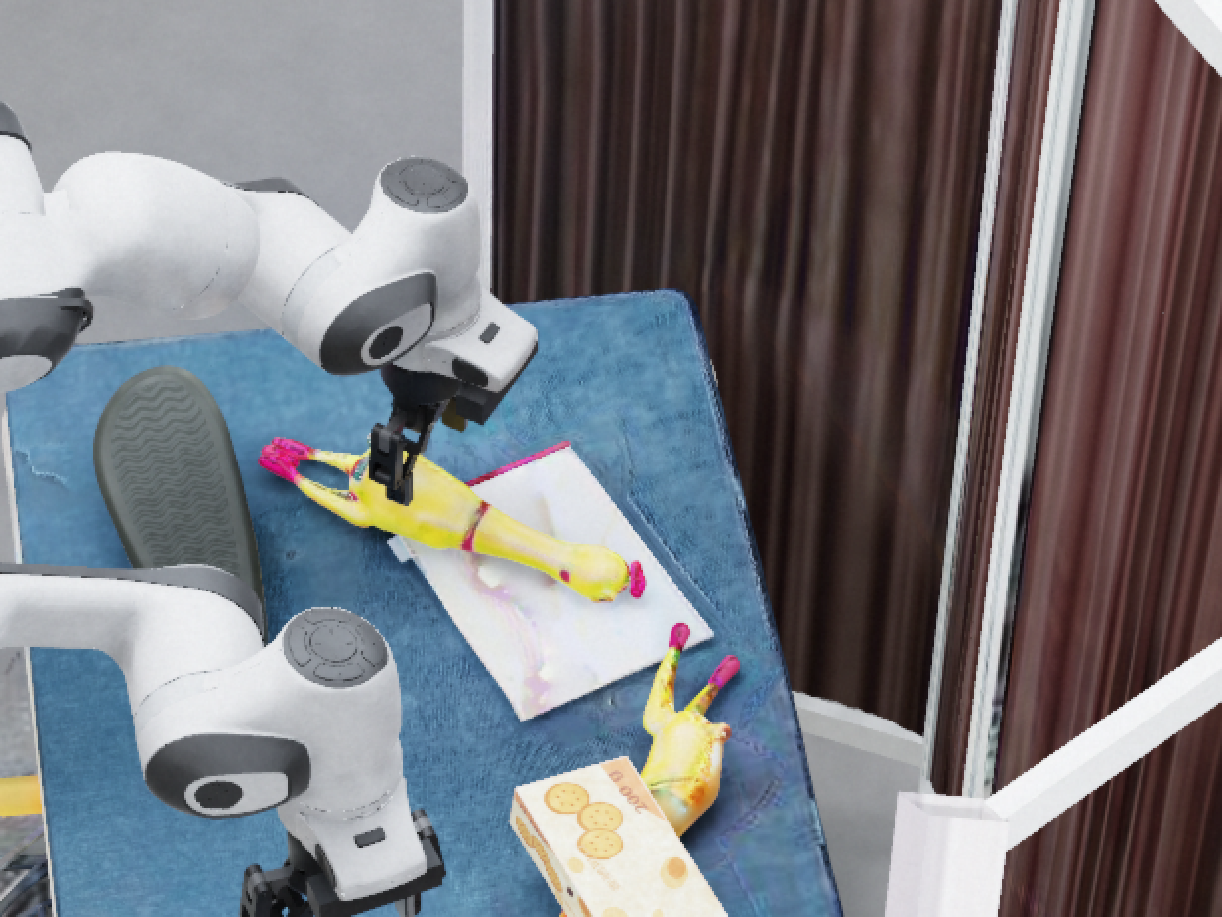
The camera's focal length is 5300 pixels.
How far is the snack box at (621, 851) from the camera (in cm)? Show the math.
True span ≈ 10.5 cm
Endpoints: (553, 894), (668, 822)
Span in the image = sqrt((668 - 553)^2 + (894 - 822)^2) = 136 px
Depth = focal length * true span / span in the image = 5300 * 10.5 / 136 = 409.2 cm
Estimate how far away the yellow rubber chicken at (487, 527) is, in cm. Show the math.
True span ≈ 34.7 cm
Endpoints: (270, 444), (644, 588)
Span in the image = sqrt((644 - 270)^2 + (588 - 444)^2) = 401 px
Depth = focal length * true span / span in the image = 5300 * 34.7 / 401 = 458.6 cm
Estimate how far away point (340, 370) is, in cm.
409.2
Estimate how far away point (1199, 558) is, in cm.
374.9
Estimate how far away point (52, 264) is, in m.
3.767
